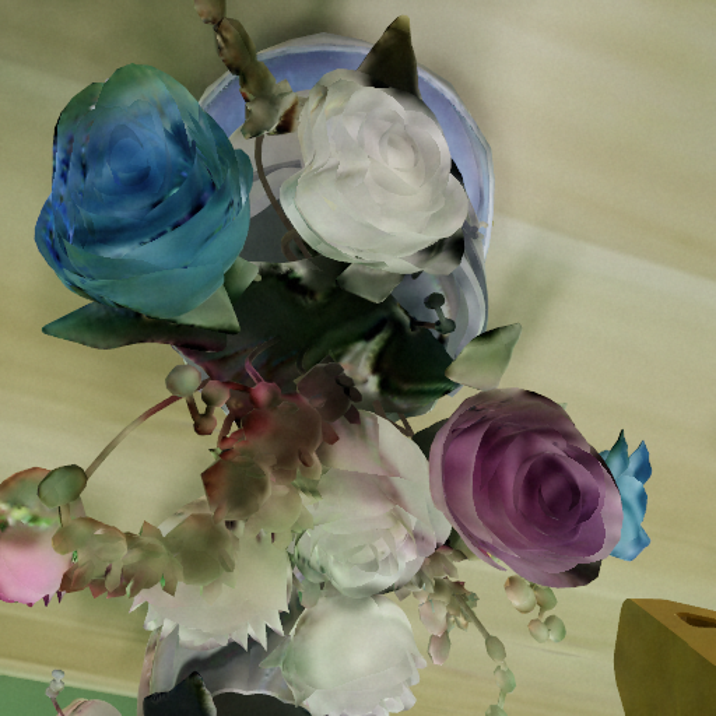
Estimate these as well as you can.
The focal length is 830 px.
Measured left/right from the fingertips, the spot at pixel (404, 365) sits 2.1 cm to the right.
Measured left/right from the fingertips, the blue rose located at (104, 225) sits 3.2 cm to the left.
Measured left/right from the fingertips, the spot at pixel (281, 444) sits 0.6 cm to the left.
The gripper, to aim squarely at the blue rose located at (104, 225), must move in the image up.
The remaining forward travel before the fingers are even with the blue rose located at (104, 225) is 2.9 cm.
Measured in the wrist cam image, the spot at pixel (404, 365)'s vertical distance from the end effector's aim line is 0.4 cm up.
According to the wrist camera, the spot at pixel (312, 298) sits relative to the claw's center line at 2.5 cm up.
